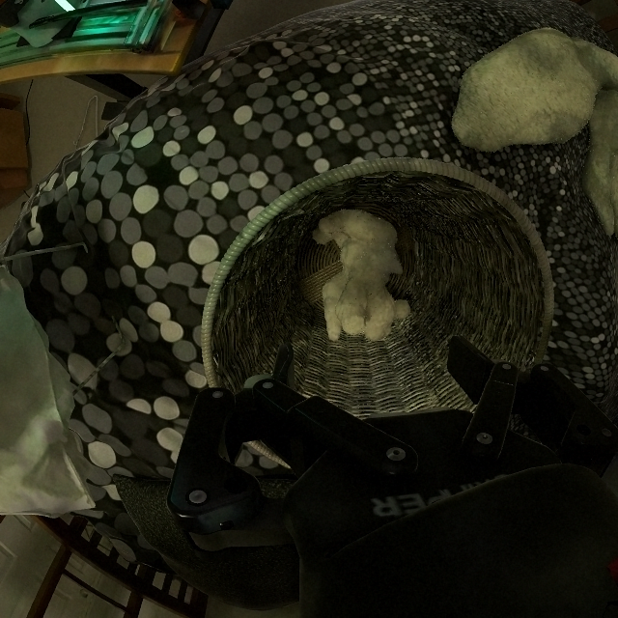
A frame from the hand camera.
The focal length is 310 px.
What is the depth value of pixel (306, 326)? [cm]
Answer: Looks like 42 centimetres.
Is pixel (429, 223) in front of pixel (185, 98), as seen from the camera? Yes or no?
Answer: yes
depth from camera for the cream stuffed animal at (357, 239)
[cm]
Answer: Approximately 37 centimetres.
